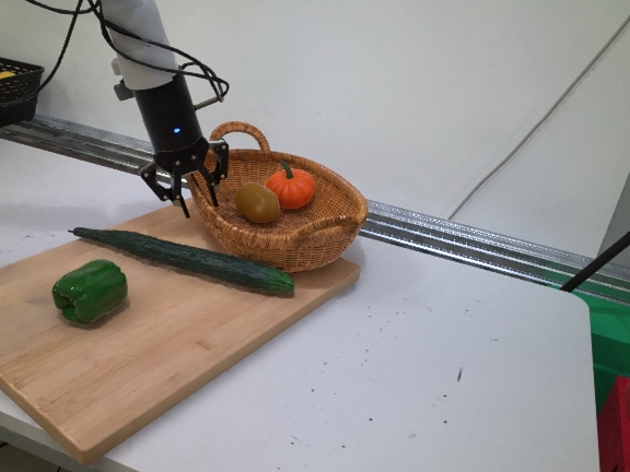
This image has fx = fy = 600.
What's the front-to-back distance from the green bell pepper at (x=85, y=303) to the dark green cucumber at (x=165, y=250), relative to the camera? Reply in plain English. I'd say 148 mm.
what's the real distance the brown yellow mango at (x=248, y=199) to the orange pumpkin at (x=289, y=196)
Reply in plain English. Roughly 77 mm.
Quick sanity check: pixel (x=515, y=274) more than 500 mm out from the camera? Yes.
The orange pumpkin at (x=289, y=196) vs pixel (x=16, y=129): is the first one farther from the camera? No.
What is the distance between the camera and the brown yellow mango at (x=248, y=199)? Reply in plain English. 990 mm.
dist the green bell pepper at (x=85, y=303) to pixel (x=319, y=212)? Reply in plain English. That's roughly 467 mm.
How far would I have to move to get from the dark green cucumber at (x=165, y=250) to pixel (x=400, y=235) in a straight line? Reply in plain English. Just about 520 mm.
